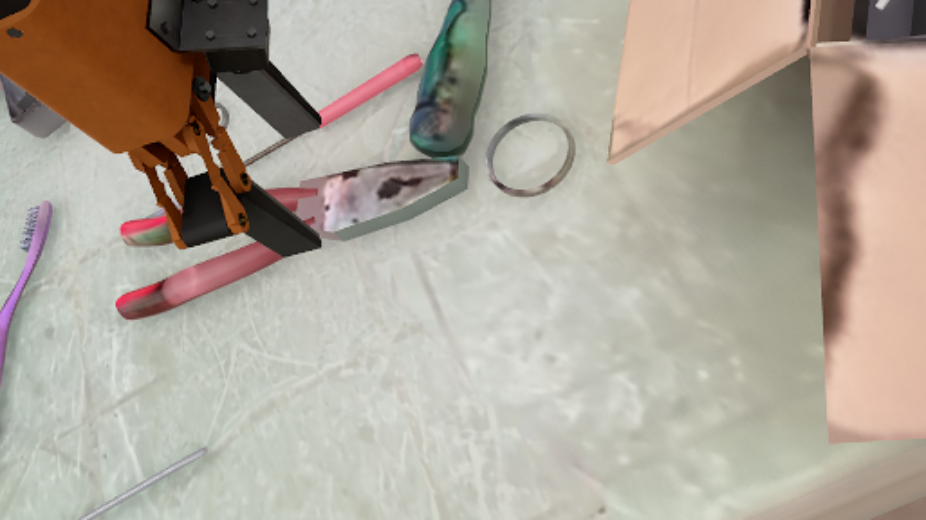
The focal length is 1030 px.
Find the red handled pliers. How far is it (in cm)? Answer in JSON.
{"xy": [342, 206], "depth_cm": 52.1}
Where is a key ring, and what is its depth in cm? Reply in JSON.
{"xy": [517, 121], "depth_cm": 50.5}
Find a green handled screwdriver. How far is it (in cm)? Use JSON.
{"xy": [464, 38], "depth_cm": 51.9}
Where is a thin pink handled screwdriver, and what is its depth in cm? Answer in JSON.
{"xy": [336, 107], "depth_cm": 56.3}
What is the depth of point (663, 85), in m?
0.365
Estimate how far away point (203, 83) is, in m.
0.413
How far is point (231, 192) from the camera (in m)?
0.417
